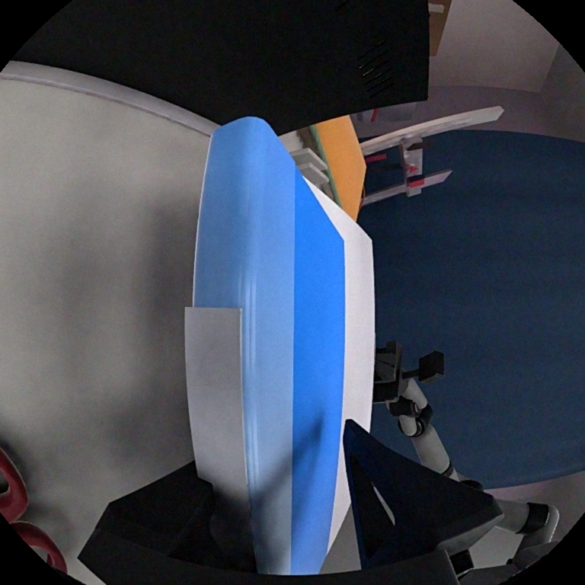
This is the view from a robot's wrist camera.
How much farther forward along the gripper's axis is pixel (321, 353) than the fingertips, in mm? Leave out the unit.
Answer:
11
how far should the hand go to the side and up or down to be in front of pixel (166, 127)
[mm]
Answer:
left 70, up 147
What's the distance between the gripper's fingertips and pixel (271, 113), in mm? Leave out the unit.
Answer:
181
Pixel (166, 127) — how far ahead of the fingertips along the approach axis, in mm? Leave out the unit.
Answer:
34
